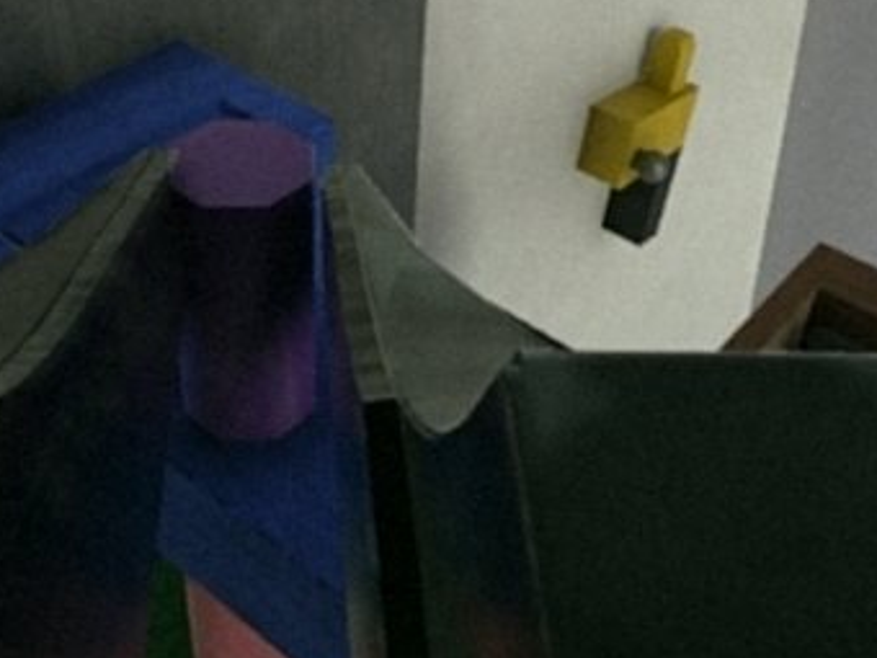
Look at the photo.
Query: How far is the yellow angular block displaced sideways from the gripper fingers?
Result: 9.8 cm to the right
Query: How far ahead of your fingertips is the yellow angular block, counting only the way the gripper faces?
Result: 12.3 cm
